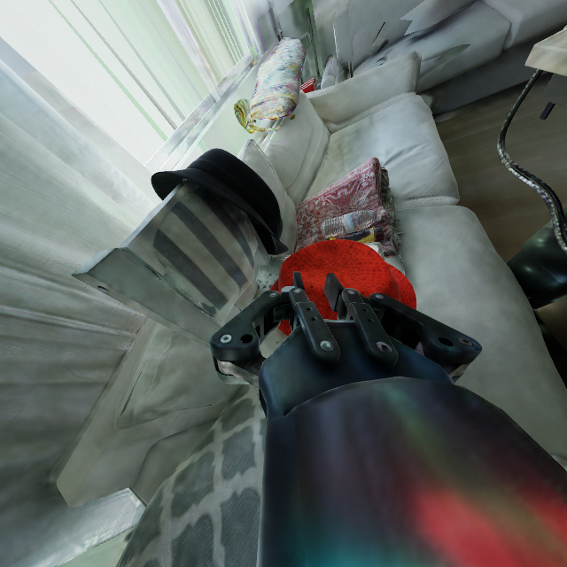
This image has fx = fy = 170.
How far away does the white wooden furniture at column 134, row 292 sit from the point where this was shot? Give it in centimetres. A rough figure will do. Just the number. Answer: 17
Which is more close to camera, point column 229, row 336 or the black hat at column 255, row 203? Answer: point column 229, row 336
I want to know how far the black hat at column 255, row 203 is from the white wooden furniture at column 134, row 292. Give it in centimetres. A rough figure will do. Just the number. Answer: 22
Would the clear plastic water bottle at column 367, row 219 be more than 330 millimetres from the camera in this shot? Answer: yes
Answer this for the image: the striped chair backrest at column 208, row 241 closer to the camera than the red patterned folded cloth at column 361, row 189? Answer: yes
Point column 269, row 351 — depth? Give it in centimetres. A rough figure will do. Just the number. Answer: 30
